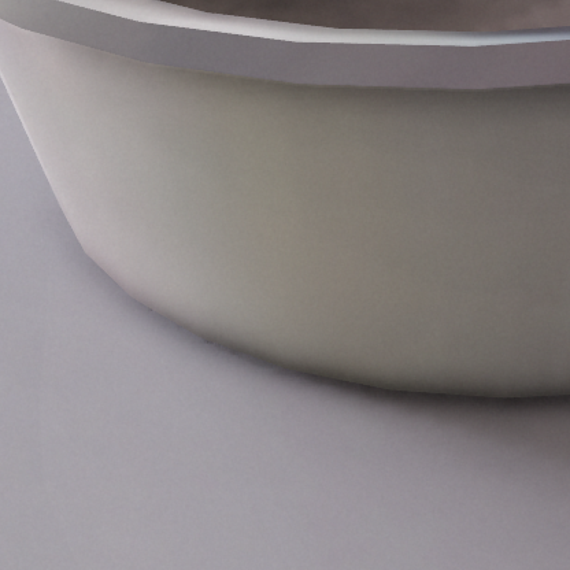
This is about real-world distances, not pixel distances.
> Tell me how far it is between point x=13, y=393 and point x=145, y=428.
about 0.041 m
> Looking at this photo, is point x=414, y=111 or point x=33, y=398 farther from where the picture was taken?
point x=33, y=398
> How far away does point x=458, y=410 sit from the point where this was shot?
about 0.509 m
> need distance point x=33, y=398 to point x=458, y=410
about 0.112 m
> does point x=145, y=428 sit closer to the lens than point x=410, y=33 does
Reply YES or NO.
NO
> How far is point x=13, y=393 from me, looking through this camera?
about 0.532 m
